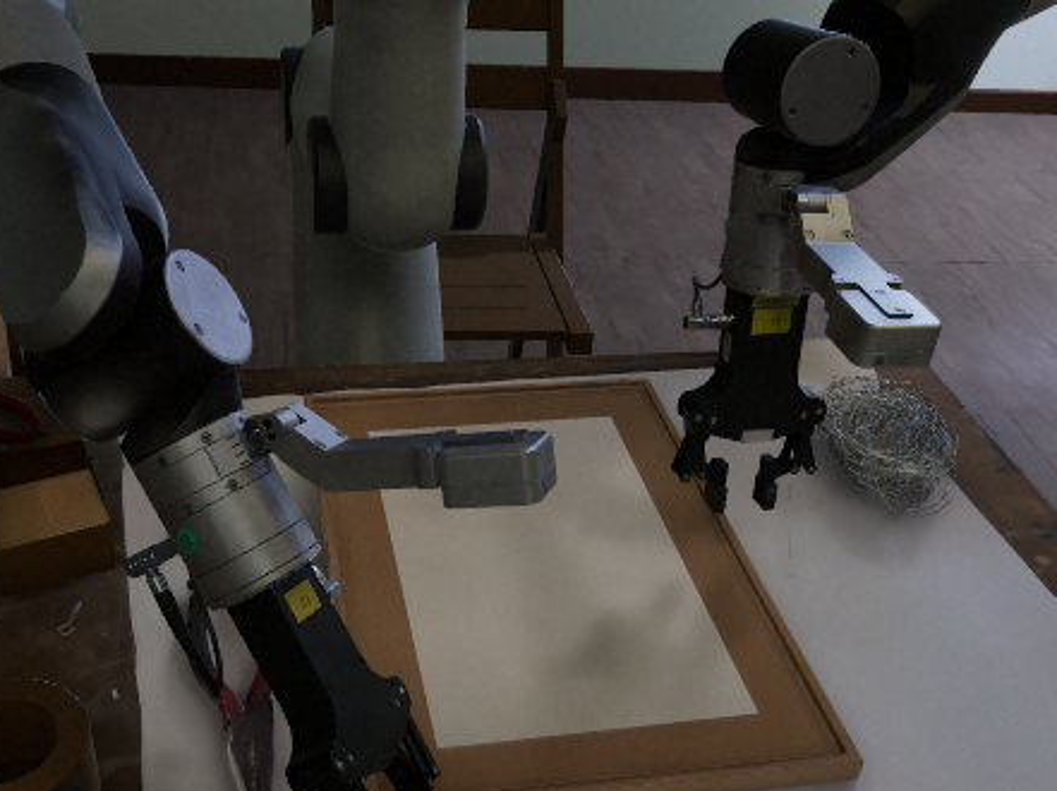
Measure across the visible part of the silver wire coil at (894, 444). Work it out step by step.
Real size ≈ 11.3 cm
Endpoints: (831, 381), (936, 486)
Apparent size = √((936 − 831)² + (486 − 381)²) = 148 px
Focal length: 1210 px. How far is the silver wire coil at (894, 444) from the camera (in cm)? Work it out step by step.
Depth = focal length × real size / apparent size = 1210 × 11.3 / 148 = 92.4 cm
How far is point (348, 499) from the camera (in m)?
0.825
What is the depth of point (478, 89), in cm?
184.6
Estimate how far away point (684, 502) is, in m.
0.844
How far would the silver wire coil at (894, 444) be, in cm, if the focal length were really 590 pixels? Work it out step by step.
Depth = focal length × real size / apparent size = 590 × 11.3 / 148 = 45.0 cm
